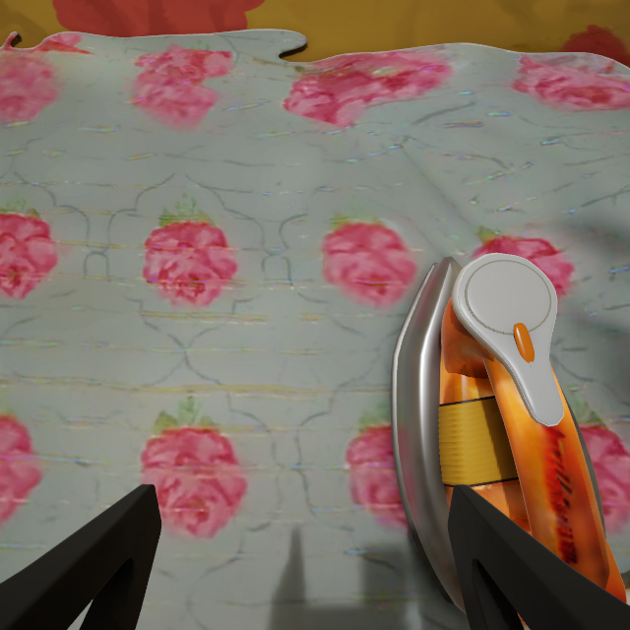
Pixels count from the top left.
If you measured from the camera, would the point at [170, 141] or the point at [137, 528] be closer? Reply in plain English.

Closer: the point at [137, 528]

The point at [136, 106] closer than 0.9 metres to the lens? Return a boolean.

True

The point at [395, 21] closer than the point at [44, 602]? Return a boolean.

False

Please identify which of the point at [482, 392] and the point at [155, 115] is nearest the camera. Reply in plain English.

The point at [482, 392] is closer to the camera.

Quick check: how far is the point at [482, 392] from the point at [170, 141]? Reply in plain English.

The distance is about 0.327 metres.

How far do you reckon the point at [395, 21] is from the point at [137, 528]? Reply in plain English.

Best guess: 0.478 metres.

